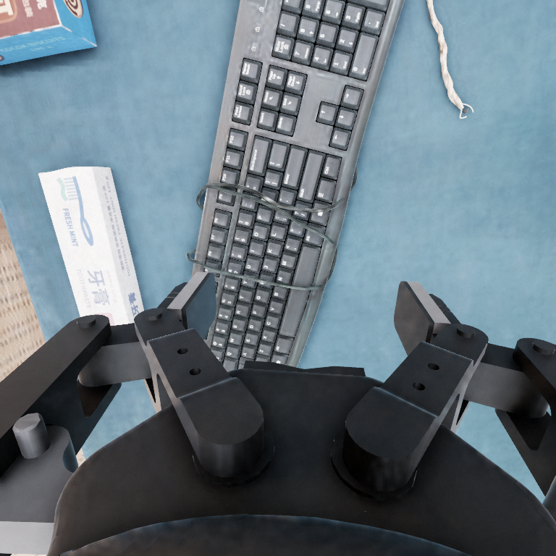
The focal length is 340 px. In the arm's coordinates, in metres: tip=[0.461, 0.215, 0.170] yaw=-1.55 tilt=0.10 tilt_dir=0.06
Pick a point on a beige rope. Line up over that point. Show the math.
Beige rope: at (436, 25)
Where the gripper would land: (306, 225)
Gap right in the picture ≈ 0.113 m
Gap up in the picture ≈ 0.187 m
Picture right, in the arm's axes = (cos(yaw), sin(yaw)) = (cos(-1.55), sin(-1.55)) = (0.021, -1.000)
Picture up, in the arm's axes = (-sin(yaw), cos(yaw)) = (1.000, 0.021)
Move = gap right * picture right + gap up * picture up = 0.113 * (0.021, -1.000) + 0.187 * (1.000, 0.021) = (0.189, -0.109) m
Target = tip + move = (0.461, 0.215) + (0.189, -0.109) = (0.650, 0.106) m
Length of the move = sqrt(0.189^2 + (-0.109)^2) = 0.218 m
Lined up to begin with (within 0.02 m)? 0.218 >= 0.02, so no
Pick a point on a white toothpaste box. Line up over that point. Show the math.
White toothpaste box: at (71, 208)
Where the gripper would land: (306, 225)
Gap right in the picture ≈ -0.252 m
Gap up in the picture ≈ 0.012 m
Picture right, in the arm's axes = (cos(yaw), sin(yaw)) = (cos(-1.55), sin(-1.55)) = (0.021, -1.000)
Picture up, in the arm's axes = (-sin(yaw), cos(yaw)) = (1.000, 0.021)
Move = gap right * picture right + gap up * picture up = -0.252 * (0.021, -1.000) + 0.012 * (1.000, 0.021) = (0.007, 0.252) m
Target = tip + move = (0.461, 0.215) + (0.007, 0.252) = (0.468, 0.467) m
Length of the move = sqrt(0.007^2 + 0.252^2) = 0.252 m
Lined up to begin with (within 0.02 m)? 0.252 >= 0.02, so no
